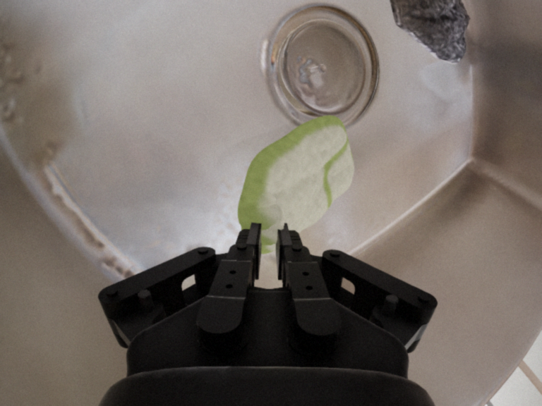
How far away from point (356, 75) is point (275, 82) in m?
0.085

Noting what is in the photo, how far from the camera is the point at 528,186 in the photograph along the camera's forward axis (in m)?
0.187

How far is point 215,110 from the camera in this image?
150 mm

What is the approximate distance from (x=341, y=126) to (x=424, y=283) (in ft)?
0.595

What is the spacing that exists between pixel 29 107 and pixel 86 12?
0.234 ft

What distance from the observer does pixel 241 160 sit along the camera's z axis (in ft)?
0.572

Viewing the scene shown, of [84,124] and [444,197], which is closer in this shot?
[84,124]

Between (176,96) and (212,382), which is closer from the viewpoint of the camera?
(212,382)

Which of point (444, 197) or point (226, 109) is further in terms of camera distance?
point (444, 197)

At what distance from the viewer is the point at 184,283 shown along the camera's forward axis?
0.200 m

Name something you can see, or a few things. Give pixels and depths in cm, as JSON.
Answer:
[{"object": "green white scrap", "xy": [305, 182], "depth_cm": 16.8}, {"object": "basin drain strainer", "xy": [323, 51], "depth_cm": 18.4}]

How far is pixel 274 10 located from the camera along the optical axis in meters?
0.129

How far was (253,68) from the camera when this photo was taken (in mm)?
148

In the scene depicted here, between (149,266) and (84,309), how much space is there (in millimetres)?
73

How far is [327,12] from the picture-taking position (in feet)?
0.476

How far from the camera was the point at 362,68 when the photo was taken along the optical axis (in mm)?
181

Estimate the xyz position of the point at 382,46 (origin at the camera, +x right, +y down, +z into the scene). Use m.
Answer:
(0.105, -0.148, 0.168)

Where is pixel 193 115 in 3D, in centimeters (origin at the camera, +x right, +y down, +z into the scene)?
(-5.2, -5.9, 14.5)
